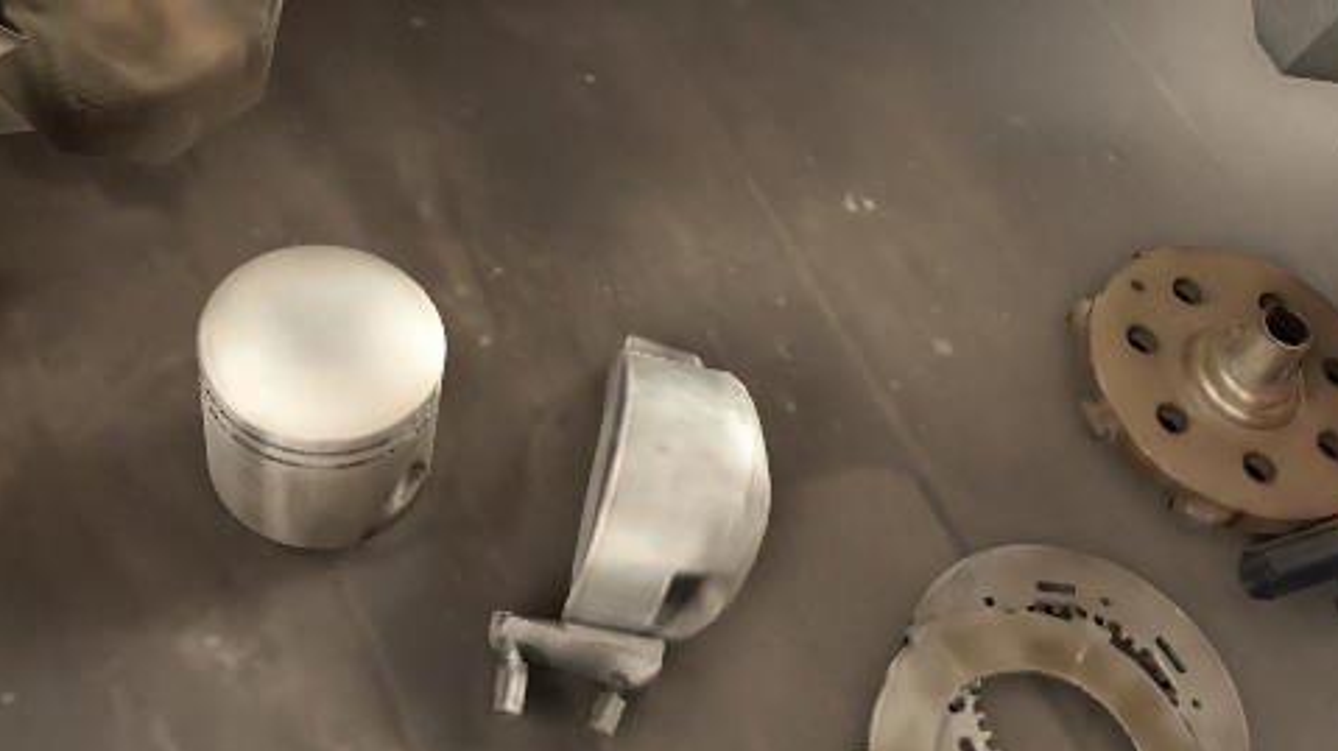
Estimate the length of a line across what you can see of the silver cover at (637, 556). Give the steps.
Actual size ≈ 8.8 cm
Edge pixels: (583, 675), (723, 371)
Apparent size = sqrt((723 - 583)^2 + (675 - 371)^2) = 335 px
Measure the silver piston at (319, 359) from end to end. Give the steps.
Actual size ≈ 7.8 cm
Edge pixels: (319, 245), (319, 549)
Apparent size = 549 - 245 = 304 px
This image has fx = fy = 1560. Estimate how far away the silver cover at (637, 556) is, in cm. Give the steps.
Depth = focal length * actual size / apparent size = 1560 * 8.8 / 335 = 41.0 cm
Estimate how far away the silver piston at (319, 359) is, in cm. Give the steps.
Depth = focal length * actual size / apparent size = 1560 * 7.8 / 304 = 40.0 cm
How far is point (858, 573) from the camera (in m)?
0.438
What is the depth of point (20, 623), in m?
0.384
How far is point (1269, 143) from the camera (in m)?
0.563
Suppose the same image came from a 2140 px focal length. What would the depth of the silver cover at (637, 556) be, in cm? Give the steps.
Depth = focal length * actual size / apparent size = 2140 * 8.8 / 335 = 56.2 cm
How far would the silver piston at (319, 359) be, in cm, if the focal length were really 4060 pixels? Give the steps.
Depth = focal length * actual size / apparent size = 4060 * 7.8 / 304 = 104.2 cm
